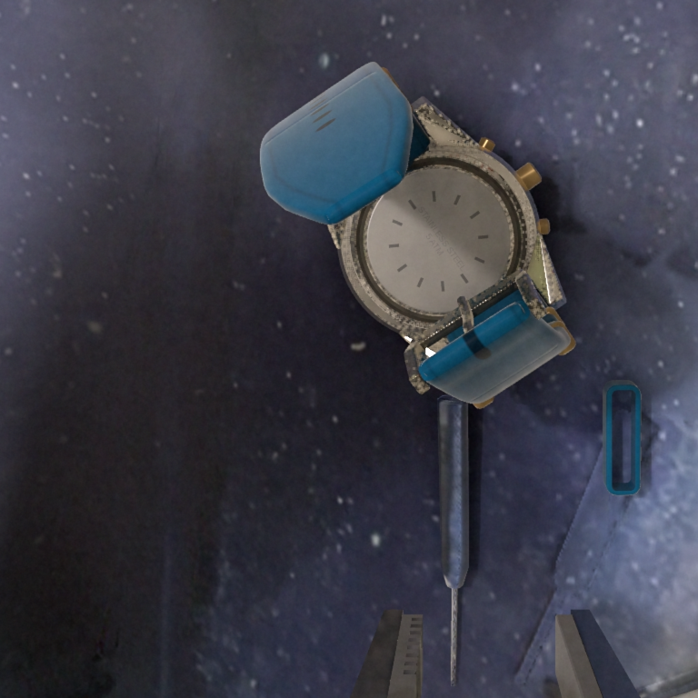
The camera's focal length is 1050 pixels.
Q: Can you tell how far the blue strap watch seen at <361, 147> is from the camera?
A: It's 14.6 cm away.
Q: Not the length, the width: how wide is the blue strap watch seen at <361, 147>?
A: My estimate is 5.2 cm.
